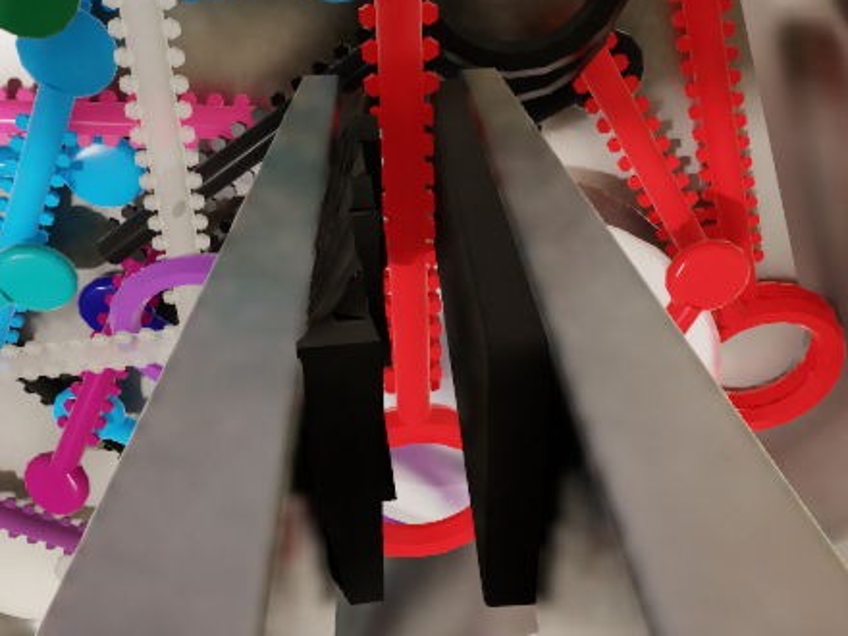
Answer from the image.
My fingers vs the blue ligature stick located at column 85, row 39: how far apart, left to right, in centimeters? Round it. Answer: left: 4 centimeters
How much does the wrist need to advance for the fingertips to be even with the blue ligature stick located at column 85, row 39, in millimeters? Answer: 12 millimeters
